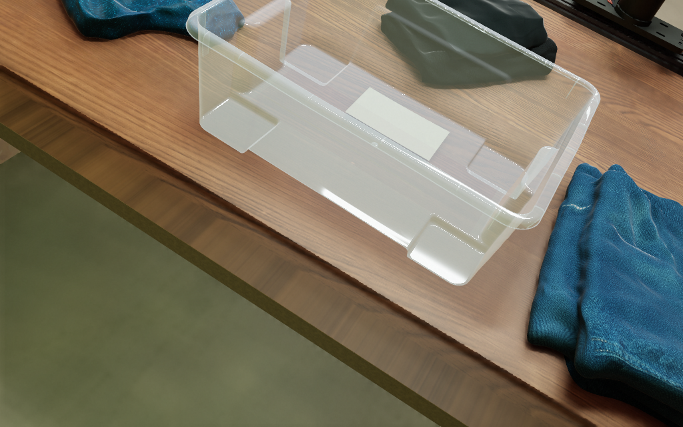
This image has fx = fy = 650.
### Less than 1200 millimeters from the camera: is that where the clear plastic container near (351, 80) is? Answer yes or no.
Yes

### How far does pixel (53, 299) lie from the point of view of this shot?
1376 millimeters

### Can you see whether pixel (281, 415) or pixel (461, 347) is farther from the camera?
Pixel (281, 415)

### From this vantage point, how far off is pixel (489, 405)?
591 millimeters

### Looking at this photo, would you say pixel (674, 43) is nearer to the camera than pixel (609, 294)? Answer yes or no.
No

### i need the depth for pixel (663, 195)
867 millimeters

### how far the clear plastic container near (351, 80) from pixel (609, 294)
411 millimeters

